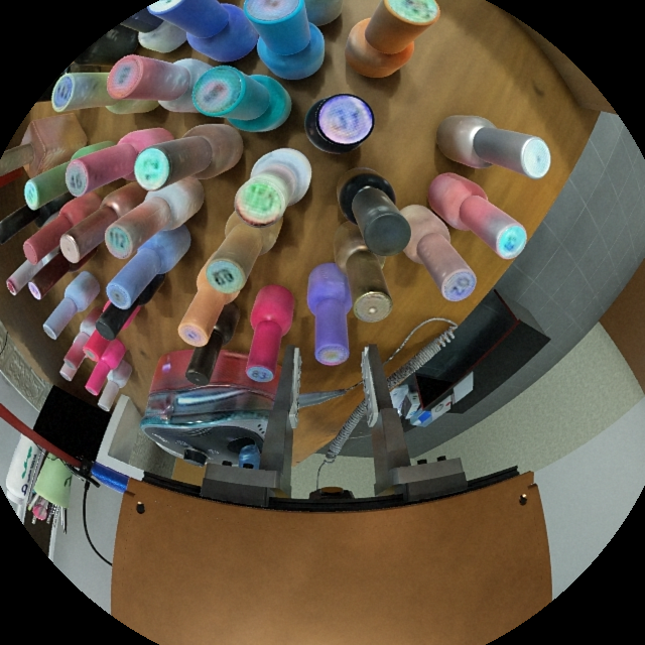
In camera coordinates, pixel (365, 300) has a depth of 10.8 centimeters.
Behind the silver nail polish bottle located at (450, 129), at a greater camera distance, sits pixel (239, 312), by 11.3 centimeters.
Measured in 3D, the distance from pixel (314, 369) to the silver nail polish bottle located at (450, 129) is 24.7 centimeters.
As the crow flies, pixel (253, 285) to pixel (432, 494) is 18.1 centimeters.
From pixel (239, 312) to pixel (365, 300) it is 13.3 centimeters.
